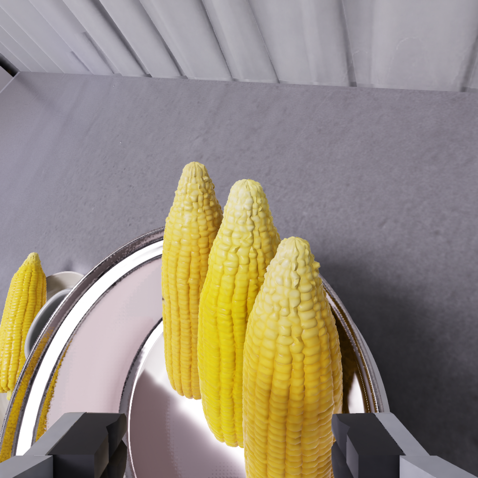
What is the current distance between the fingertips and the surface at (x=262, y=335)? Approx. 0.045 metres.
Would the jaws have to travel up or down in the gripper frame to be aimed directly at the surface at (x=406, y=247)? Up.
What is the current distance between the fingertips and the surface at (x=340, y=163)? Approx. 0.338 metres.
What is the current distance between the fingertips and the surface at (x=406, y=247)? Approx. 0.268 metres.
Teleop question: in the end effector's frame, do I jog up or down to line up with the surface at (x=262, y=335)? Up.
